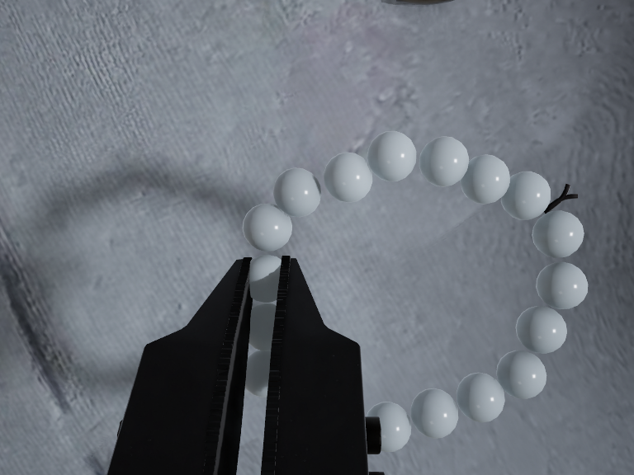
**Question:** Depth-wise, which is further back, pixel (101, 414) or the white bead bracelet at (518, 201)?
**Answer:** Pixel (101, 414)

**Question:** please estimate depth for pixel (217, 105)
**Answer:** 200 millimeters

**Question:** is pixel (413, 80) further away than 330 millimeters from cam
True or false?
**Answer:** False

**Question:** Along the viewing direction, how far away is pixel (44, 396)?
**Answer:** 209 millimeters

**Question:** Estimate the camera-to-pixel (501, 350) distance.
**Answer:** 208 millimeters

